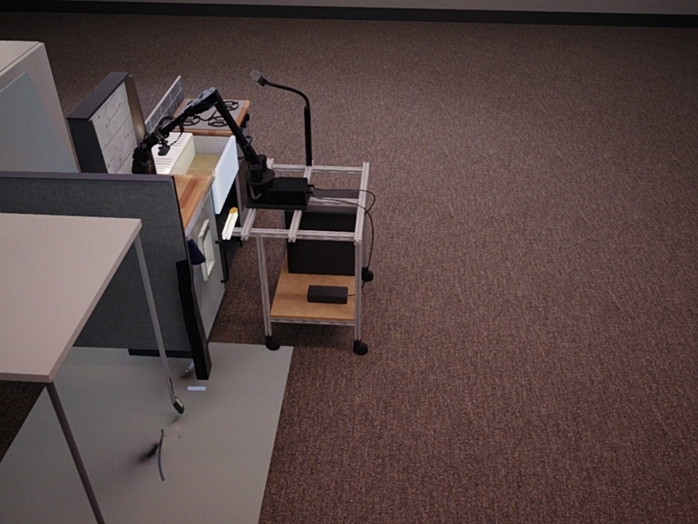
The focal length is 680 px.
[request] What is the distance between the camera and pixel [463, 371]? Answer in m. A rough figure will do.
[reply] 2.3
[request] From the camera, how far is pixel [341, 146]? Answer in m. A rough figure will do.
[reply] 3.7
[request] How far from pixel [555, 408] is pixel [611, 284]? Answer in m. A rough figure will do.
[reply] 0.7
